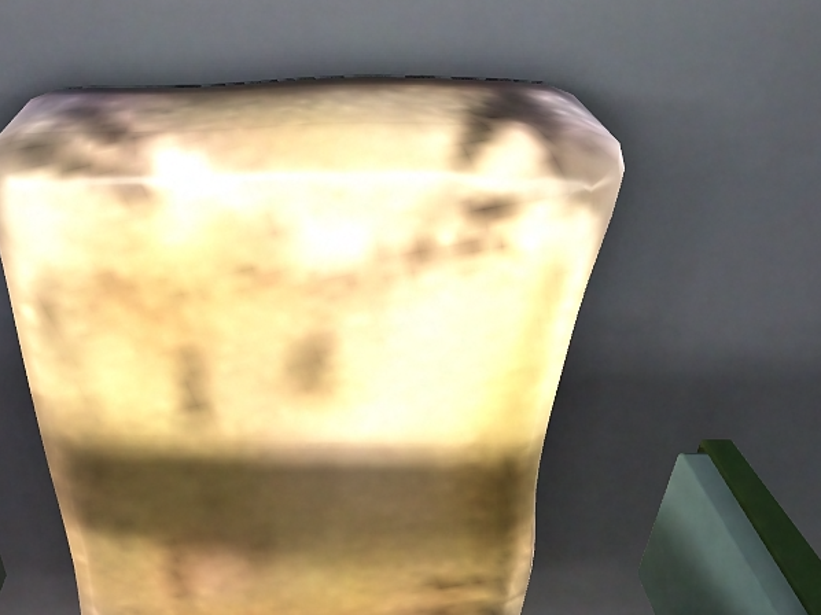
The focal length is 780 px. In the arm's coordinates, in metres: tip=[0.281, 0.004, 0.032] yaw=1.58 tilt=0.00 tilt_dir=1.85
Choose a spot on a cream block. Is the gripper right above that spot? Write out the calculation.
Cream block: pixel (297, 431)
Where the gripper would land: (316, 455)
Gap right in the image ≈ -0.003 m
Gap up in the image ≈ 0.004 m
Image right, in the arm's axes = (cos(yaw), sin(yaw)) = (cos(1.58), sin(1.58)) = (-0.009, 1.000)
Image up, in the arm's axes = (-sin(yaw), cos(yaw)) = (-1.000, -0.009)
Move = gap right × image right + gap up × image up = -0.003 × (-0.009, 1.000) + 0.004 × (-1.000, -0.009) = (-0.004, -0.003) m
Goal = tip + move = (0.281, 0.004) + (-0.004, -0.003) = (0.277, 0.001) m
Distance to move = √((-0.004)² + (-0.003)²) = 0.005 m
Lined up (within 0.02 m)? 0.005 < 0.02, so yes
